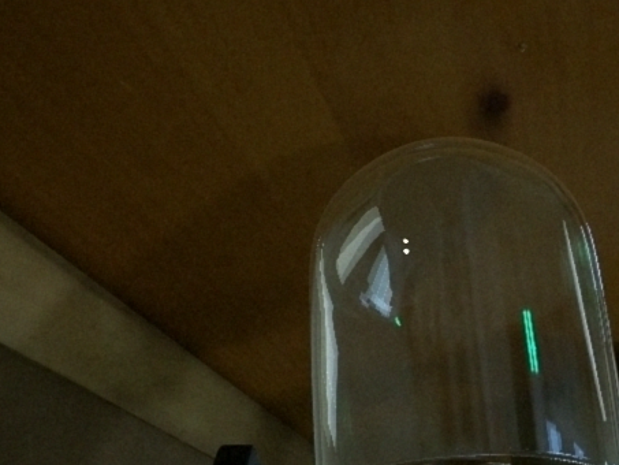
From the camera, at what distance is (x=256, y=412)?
1.055ft

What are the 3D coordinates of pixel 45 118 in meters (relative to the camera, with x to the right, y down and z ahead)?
(-0.086, -0.039, 0.177)

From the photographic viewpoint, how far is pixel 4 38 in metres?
0.158

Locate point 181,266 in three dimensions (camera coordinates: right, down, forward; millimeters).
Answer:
(-55, 16, 227)

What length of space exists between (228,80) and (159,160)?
0.047 m

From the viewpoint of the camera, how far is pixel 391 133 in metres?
0.156

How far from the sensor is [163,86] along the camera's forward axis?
0.160m

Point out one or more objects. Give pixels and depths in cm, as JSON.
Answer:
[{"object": "clear glass", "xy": [422, 361], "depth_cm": 8.3}]

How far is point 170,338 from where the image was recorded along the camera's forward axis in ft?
0.894

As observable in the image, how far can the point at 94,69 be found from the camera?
16.0 centimetres

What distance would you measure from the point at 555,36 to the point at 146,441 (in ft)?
0.854

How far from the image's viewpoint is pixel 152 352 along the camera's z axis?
0.856 ft

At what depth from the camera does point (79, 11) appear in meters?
0.147

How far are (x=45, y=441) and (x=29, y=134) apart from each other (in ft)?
0.413

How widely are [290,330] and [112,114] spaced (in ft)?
0.458
